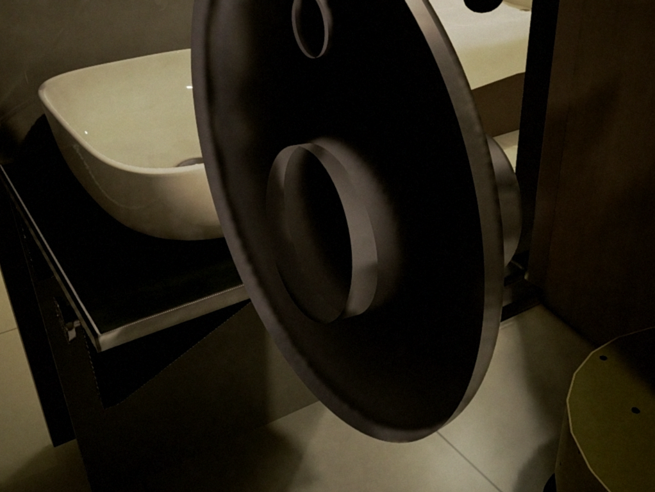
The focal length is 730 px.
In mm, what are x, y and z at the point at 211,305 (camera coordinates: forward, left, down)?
(782, 124, 64)

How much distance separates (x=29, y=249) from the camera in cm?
109.0

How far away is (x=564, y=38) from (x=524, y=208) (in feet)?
1.55

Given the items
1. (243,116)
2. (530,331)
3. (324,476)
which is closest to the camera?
(243,116)

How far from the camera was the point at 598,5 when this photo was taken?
1579 mm

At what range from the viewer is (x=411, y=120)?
0.18 metres

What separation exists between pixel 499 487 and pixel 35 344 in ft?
3.21

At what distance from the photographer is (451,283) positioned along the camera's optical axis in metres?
0.19

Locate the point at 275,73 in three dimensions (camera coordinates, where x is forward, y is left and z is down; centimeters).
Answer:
(24.3, 1.7, -5.7)

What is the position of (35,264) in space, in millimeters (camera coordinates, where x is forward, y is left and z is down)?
(1105, 441, 28)

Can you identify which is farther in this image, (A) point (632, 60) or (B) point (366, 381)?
(A) point (632, 60)

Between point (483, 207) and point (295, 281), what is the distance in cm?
11.8

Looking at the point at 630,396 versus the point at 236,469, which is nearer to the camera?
the point at 630,396

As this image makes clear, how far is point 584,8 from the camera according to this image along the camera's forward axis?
1621 mm

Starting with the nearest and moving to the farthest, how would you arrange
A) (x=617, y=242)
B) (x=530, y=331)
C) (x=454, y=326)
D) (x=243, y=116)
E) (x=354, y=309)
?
(x=454, y=326), (x=354, y=309), (x=243, y=116), (x=617, y=242), (x=530, y=331)

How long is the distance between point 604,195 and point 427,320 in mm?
1619

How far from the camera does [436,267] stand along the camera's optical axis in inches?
7.69

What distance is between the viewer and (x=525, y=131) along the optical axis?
1.89 meters

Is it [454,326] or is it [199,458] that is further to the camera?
[199,458]

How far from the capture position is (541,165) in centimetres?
186.7

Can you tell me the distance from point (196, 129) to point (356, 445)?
820mm

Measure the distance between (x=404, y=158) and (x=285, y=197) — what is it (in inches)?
3.19

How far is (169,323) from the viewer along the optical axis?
76.2 centimetres
